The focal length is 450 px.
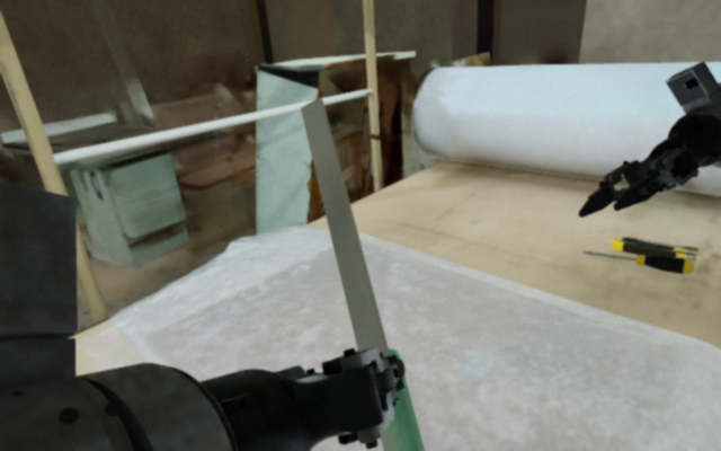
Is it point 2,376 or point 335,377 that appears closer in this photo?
point 2,376

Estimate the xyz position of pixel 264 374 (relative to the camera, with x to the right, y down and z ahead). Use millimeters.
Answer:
(-40, 63, 190)

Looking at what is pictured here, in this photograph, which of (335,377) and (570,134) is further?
(570,134)

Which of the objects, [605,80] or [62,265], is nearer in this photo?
[62,265]

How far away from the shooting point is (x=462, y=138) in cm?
149.6

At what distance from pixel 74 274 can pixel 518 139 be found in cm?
138.5

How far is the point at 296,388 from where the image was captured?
0.629 feet

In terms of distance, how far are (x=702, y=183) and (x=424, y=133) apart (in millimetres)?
803

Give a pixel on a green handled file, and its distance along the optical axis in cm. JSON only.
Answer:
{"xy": [366, 300], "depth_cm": 31.3}

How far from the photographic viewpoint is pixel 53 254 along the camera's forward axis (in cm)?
12.5

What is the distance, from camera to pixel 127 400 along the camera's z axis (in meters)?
0.12

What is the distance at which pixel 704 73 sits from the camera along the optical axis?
58.3cm

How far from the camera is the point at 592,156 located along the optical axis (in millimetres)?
1249

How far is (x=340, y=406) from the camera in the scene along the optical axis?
0.19 meters

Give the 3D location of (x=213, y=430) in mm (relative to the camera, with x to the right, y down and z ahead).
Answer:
(-42, 58, 128)

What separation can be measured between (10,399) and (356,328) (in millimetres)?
228

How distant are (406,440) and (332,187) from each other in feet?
0.58

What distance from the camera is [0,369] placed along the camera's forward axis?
107mm
